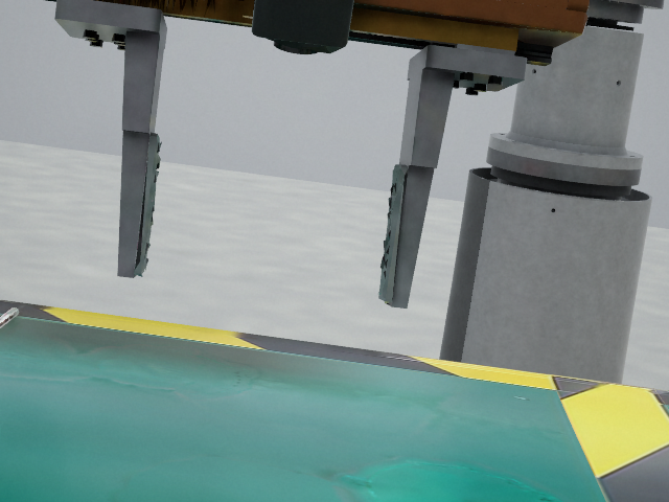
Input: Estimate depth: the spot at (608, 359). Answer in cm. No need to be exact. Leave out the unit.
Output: 109
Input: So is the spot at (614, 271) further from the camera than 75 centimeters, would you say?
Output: yes
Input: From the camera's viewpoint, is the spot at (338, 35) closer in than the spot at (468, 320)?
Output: yes
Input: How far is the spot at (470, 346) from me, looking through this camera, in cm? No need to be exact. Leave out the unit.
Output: 110
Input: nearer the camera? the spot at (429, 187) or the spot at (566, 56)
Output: spot at (429, 187)
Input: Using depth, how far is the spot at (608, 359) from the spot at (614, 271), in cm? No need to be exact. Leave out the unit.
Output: 8
